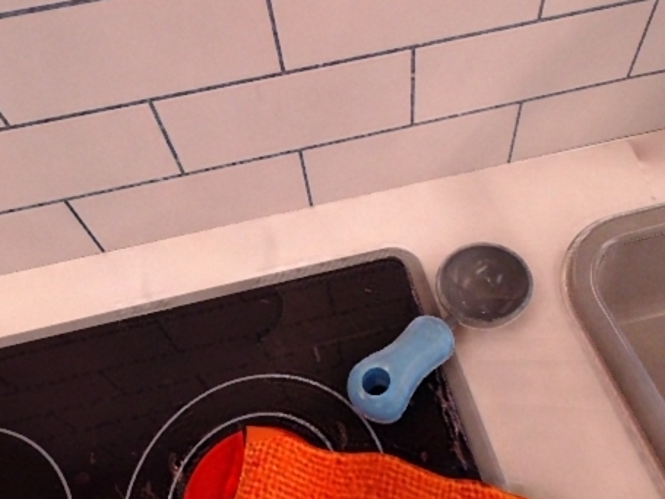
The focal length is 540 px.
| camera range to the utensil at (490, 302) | 21.7 cm |
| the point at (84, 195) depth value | 23.1 cm |
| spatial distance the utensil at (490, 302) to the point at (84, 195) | 17.3 cm |
